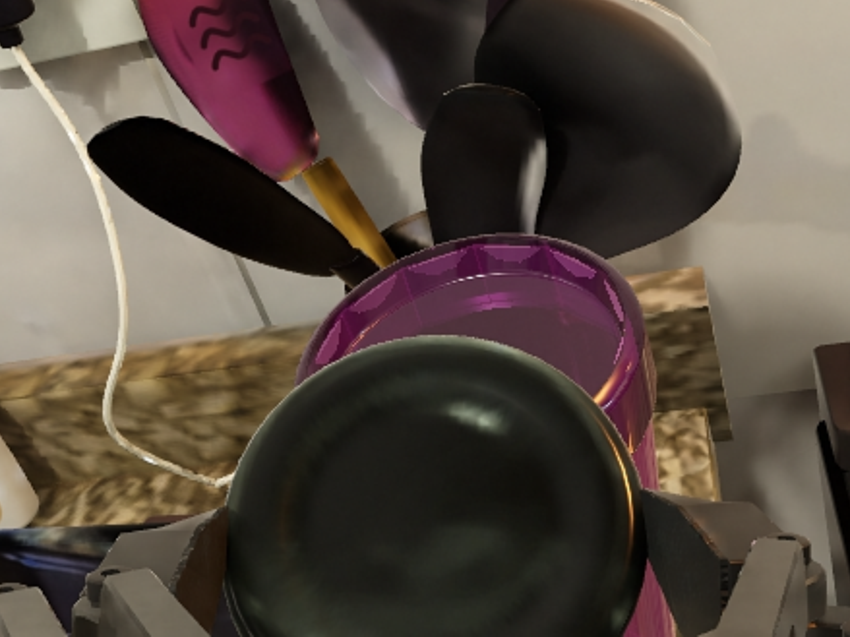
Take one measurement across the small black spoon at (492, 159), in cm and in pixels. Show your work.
Real span ≈ 3.9 cm
Edges: (420, 168), (545, 153)
Apparent span = √((545 - 420)² + (168 - 153)²) = 126 px
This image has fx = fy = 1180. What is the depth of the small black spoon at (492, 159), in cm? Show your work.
Depth = focal length × real span / apparent span = 1180 × 3.9 / 126 = 36.5 cm
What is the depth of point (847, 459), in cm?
50.9
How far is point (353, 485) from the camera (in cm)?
22.3
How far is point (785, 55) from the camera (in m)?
0.461
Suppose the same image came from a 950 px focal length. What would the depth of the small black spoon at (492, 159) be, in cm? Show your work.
Depth = focal length × real span / apparent span = 950 × 3.9 / 126 = 29.4 cm
